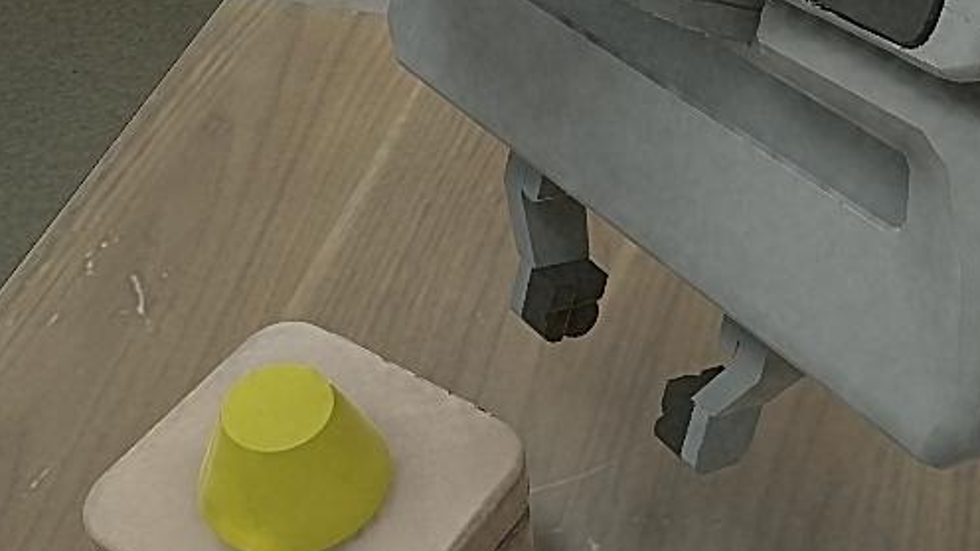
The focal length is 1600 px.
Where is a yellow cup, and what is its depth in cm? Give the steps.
Pixel: (307, 439)
Endpoints: (217, 536), (351, 403)
Apparent span = √((351 - 217)² + (536 - 403)²) = 189 px
Real span ≈ 5.0 cm
Depth = focal length · real span / apparent span = 1600 · 5.0 / 189 = 42.3 cm
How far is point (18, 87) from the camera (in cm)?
216.4
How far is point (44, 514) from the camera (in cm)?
50.6
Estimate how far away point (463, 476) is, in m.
0.438
